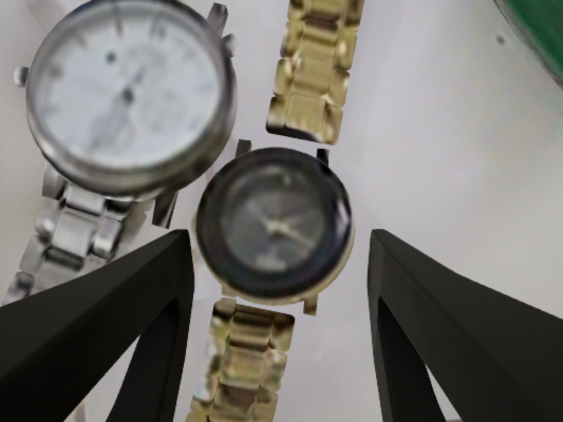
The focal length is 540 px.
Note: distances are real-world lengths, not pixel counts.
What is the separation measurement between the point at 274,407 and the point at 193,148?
5.3 cm

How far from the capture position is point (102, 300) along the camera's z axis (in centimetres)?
6.6

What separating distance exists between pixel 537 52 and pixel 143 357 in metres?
0.102

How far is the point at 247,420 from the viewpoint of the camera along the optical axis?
0.347 feet

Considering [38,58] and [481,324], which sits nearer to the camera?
[481,324]

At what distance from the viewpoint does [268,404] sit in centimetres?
10.6

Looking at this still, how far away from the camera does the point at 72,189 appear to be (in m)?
0.105

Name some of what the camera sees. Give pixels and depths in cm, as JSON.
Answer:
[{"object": "silver bracelet watch", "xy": [142, 62], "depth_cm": 10.1}, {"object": "gold bracelet watch", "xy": [284, 208], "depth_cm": 10.6}]

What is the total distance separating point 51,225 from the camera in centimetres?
10.6

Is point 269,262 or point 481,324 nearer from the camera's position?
point 481,324

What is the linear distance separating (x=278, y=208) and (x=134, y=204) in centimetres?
3.1

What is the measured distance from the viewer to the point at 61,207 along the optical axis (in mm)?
106

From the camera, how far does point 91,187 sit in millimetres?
98

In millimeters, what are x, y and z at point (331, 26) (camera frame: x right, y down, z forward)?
(10, -39, 113)

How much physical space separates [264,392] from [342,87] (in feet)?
0.211

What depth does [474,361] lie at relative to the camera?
0.051m

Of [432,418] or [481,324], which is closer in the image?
[481,324]

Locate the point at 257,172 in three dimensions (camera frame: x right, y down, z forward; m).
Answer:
(-0.005, -0.008, 0.107)
